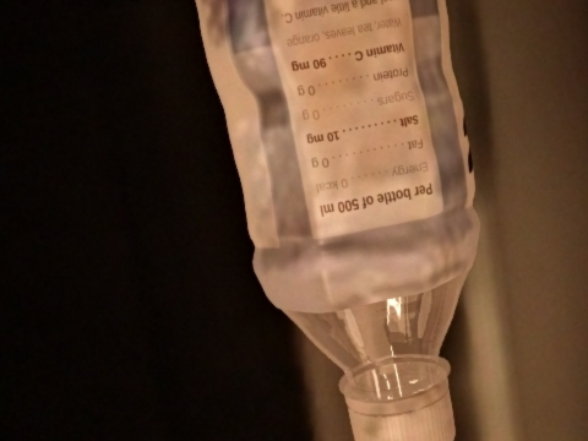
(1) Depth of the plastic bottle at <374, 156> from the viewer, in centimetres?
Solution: 20.2
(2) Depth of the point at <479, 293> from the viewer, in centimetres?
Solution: 27.0
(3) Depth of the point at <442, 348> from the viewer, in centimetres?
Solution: 27.5
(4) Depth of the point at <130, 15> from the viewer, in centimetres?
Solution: 26.5
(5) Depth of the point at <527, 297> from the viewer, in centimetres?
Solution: 26.9
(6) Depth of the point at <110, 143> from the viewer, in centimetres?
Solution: 27.3
